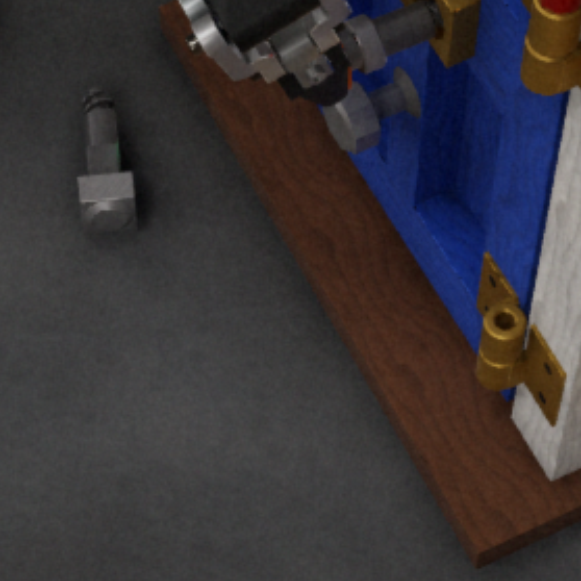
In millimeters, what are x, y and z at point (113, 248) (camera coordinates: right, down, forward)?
(-65, -15, 937)

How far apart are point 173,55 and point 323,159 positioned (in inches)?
3.25

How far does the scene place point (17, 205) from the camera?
946 millimetres

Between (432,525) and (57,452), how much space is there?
0.439 feet

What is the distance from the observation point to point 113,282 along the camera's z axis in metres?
0.930

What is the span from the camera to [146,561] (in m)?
0.875

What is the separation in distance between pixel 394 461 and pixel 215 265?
4.01 inches

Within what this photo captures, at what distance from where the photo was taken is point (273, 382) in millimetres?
910

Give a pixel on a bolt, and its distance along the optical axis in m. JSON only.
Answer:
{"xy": [113, 209], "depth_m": 0.924}

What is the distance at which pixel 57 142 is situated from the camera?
95.9 centimetres

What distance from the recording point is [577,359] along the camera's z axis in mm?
797

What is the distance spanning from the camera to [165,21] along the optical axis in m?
0.971

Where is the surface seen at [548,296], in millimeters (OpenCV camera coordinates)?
(81, 2, 798)

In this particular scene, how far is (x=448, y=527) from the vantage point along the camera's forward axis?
2.895 ft
